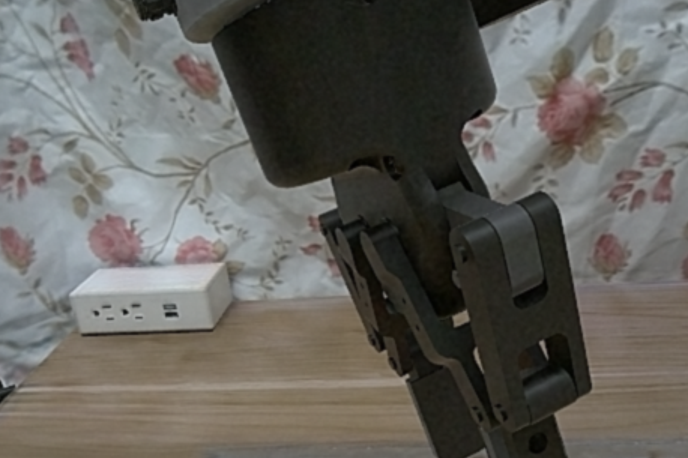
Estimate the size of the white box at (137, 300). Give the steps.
Actual size: about 15.5 cm
Edge pixels: (70, 304), (231, 296)
Apparent size = sqrt((231 - 70)^2 + (304 - 296)^2) = 161 px
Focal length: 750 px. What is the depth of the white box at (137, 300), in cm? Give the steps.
Distance = focal length * actual size / apparent size = 750 * 15.5 / 161 = 72.2 cm
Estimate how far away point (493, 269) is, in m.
0.177
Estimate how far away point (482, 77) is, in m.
0.208
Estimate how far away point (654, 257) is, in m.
0.707
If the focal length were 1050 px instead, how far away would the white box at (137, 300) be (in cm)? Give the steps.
Distance = focal length * actual size / apparent size = 1050 * 15.5 / 161 = 101.1 cm
